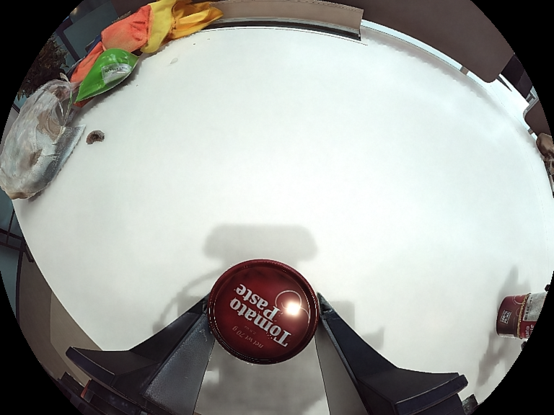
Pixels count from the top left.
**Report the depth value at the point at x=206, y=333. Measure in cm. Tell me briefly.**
In this image, the depth of the point at x=206, y=333 is roughly 7.5 cm.

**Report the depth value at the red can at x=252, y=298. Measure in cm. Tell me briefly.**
In this image, the depth of the red can at x=252, y=298 is roughly 8.0 cm.

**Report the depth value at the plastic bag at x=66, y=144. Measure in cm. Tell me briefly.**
In this image, the depth of the plastic bag at x=66, y=144 is roughly 17.5 cm.

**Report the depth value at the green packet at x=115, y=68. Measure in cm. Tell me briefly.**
In this image, the depth of the green packet at x=115, y=68 is roughly 19.7 cm.

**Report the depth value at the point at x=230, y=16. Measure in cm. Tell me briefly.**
In this image, the depth of the point at x=230, y=16 is roughly 31.5 cm.

